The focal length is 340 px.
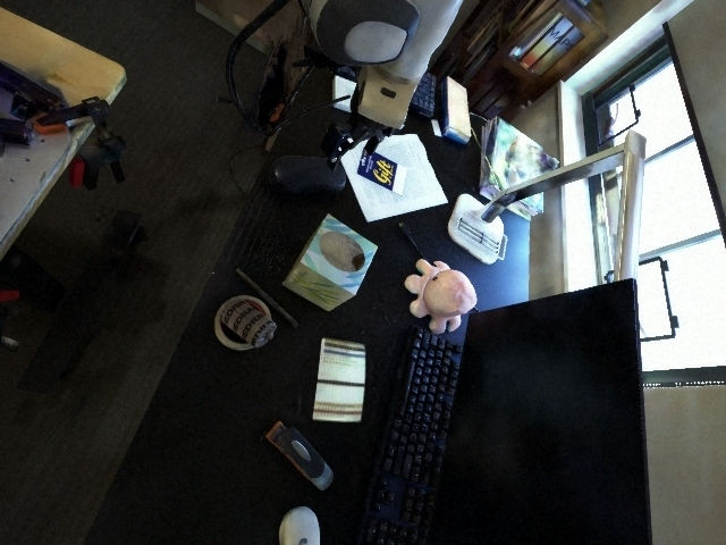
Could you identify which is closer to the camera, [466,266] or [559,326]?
[559,326]

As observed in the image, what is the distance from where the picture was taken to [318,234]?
1.959ft

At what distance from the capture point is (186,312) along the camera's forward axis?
124.2 centimetres

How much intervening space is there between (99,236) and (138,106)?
23.34 inches

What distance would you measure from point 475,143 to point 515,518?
1.001 meters

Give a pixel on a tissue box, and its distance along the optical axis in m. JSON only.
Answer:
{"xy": [311, 277], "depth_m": 0.597}

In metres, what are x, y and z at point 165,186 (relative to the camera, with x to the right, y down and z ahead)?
(-0.778, -0.337, 1.348)

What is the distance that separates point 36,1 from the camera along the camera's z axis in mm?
1356

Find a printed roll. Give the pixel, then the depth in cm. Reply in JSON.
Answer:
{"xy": [245, 327], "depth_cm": 56.0}

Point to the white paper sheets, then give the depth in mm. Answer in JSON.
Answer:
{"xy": [374, 202], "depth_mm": 841}

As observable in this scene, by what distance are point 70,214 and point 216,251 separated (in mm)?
474

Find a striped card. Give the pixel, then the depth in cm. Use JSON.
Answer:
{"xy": [334, 405], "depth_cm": 64.2}

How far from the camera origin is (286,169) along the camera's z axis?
0.708 metres

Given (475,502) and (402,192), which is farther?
(402,192)

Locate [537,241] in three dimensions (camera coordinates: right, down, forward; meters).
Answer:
(0.621, -0.111, 1.224)

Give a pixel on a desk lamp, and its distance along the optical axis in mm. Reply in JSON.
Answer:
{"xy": [634, 168], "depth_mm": 625}

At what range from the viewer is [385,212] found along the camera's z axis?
2.771 ft

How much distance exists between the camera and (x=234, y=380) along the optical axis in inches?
22.97

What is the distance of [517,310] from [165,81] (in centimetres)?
169.0

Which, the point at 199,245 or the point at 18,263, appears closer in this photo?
the point at 18,263

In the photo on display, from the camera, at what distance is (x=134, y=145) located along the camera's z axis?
1.346 m

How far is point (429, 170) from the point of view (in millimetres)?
962
